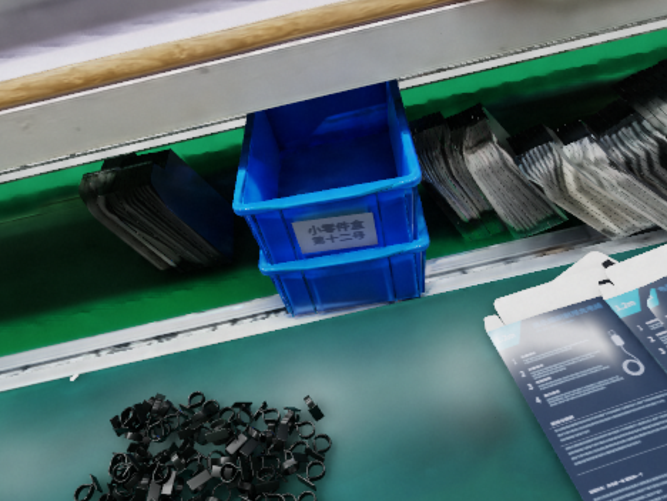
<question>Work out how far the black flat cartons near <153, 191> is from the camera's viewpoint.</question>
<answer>Approximately 18.8 inches.</answer>
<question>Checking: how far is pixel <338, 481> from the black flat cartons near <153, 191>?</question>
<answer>About 11.0 inches, straight-line.</answer>
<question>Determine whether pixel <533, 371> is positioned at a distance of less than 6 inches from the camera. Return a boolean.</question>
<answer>False</answer>
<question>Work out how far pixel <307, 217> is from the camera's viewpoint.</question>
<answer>Close to 15.7 inches.</answer>
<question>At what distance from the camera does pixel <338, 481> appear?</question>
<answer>Pixel <338, 481> sits about 14.1 inches away.</answer>
